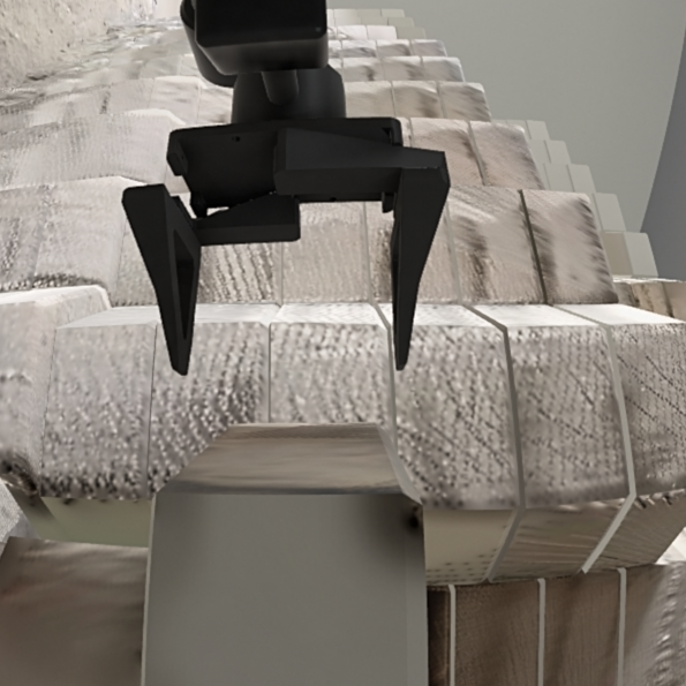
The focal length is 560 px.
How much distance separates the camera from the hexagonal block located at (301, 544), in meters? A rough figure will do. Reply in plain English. The depth is 0.13 meters.
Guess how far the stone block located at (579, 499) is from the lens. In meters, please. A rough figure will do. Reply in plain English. 0.31 meters.
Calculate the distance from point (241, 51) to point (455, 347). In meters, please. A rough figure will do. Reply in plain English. Estimated: 0.23 meters.
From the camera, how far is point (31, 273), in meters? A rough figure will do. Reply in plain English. The camera is 0.44 meters from point (31, 273).
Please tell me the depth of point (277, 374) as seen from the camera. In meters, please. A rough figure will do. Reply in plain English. Its depth is about 0.34 meters.
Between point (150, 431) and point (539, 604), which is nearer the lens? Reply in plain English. Point (150, 431).
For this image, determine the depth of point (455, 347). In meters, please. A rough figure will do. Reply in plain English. About 0.34 meters from the camera.
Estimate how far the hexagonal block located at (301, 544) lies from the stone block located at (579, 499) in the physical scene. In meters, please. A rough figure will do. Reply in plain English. Looks like 0.24 meters.
